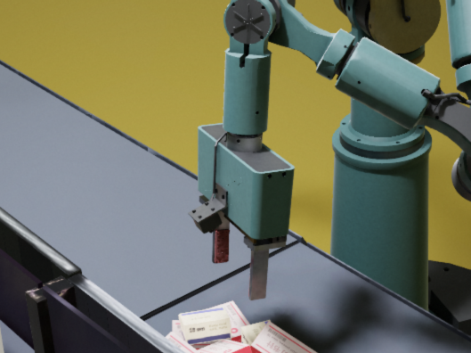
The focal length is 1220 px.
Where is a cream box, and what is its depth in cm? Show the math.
Location: (207, 329)
Edges: (180, 330), (229, 322)
Apparent size = sqrt((229 - 180)^2 + (330 - 322)^2) = 50 px
Actual size: about 5.7 cm
Depth = focal length * actual size / apparent size = 1220 * 5.7 / 50 = 139.1 cm
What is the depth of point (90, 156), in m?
1.868
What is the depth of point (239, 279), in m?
1.560
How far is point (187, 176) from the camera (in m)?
1.795
